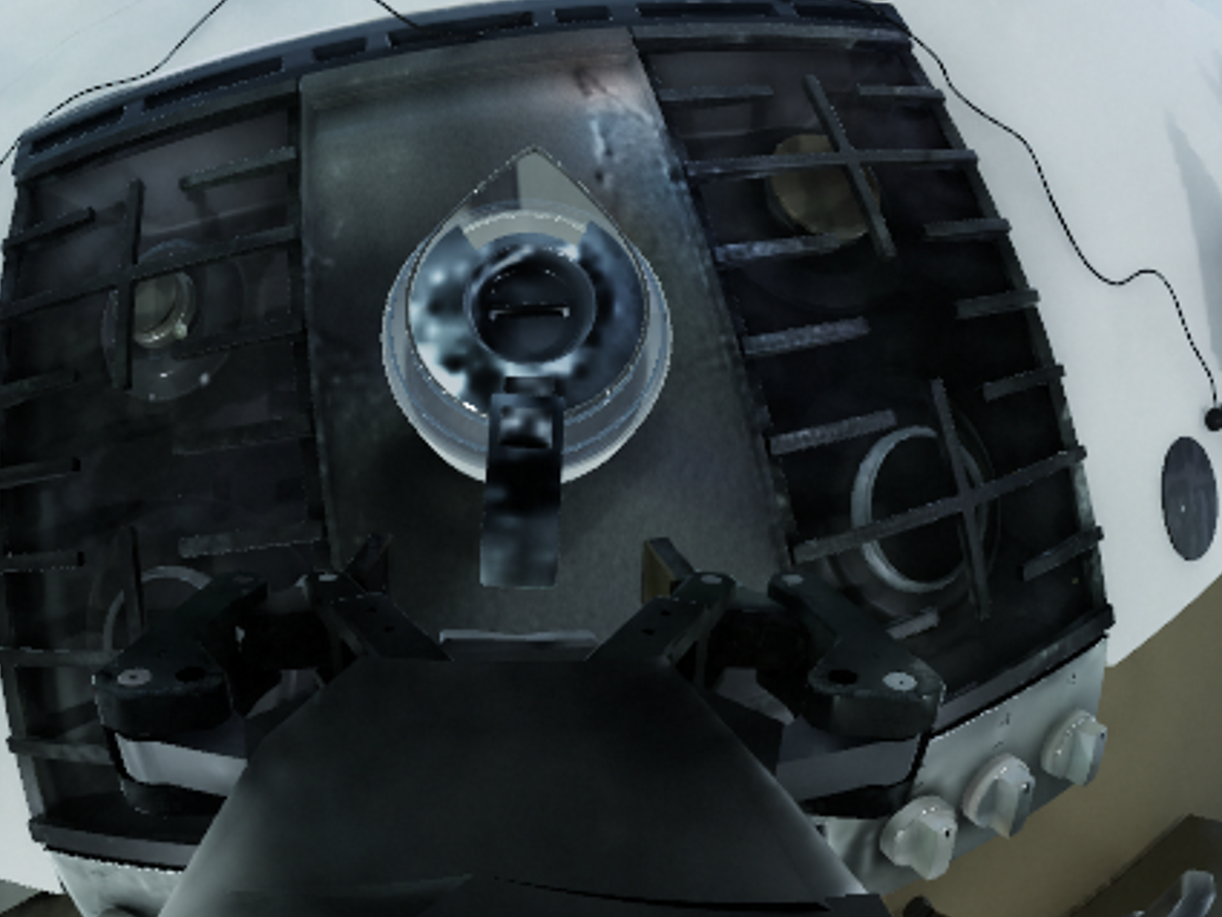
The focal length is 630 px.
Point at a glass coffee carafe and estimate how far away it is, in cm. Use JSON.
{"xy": [478, 366], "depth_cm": 23.1}
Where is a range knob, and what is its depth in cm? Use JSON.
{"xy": [1007, 780], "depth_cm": 25.8}
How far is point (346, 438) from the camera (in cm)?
32.2
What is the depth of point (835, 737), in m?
0.082
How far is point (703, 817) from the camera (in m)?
0.038
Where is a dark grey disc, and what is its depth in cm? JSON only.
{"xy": [1197, 492], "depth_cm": 32.1}
